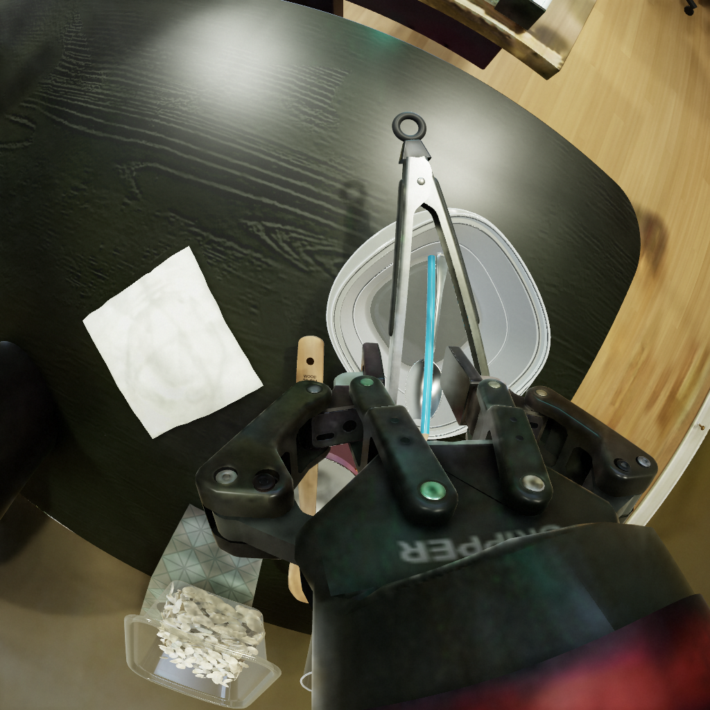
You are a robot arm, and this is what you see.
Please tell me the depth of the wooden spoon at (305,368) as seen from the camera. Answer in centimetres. 29.1 centimetres
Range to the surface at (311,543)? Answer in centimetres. 6.8 centimetres
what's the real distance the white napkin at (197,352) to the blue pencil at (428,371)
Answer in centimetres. 22.7 centimetres
